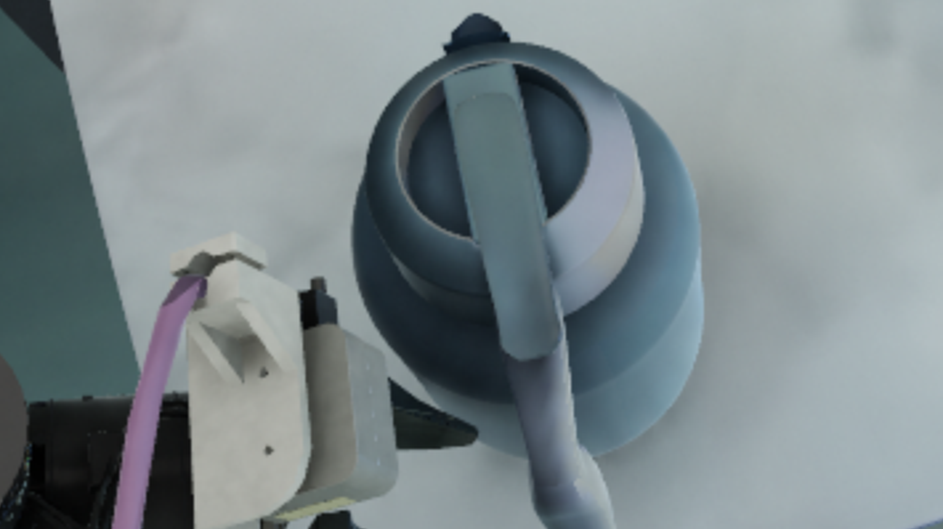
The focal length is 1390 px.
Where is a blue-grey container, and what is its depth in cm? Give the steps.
Position in the image: (596, 386)
Edge pixels: (420, 382), (679, 155)
Size in pixels = sqrt((679 - 420)**2 + (382 - 155)**2) = 344 px
Real size ~ 13.1 cm
Depth = focal length * real size / size in pixels = 1390 * 13.1 / 344 = 52.9 cm
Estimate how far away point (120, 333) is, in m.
1.504
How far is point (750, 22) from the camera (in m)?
0.733
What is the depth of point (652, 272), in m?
0.509
